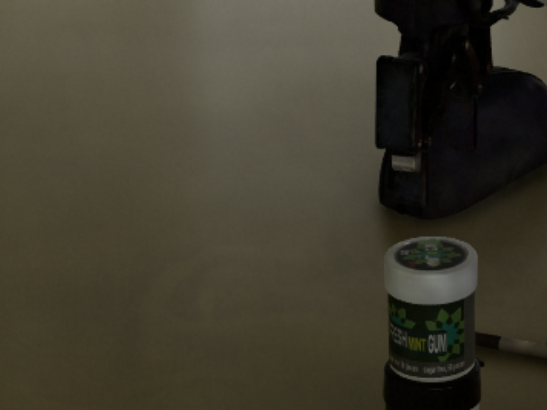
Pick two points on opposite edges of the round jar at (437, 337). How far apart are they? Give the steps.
True span ≈ 5.6 cm
Endpoints: (389, 337), (474, 337)
Span in the image = 474 − 389 = 85 px
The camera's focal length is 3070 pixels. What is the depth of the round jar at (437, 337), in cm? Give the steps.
Distance = focal length × true span / span in the image = 3070 × 5.6 / 85 = 202.3 cm
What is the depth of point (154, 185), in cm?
256.3
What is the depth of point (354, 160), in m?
2.589
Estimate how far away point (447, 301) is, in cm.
198.8
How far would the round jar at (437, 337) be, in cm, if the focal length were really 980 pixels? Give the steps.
Distance = focal length × true span / span in the image = 980 × 5.6 / 85 = 64.6 cm
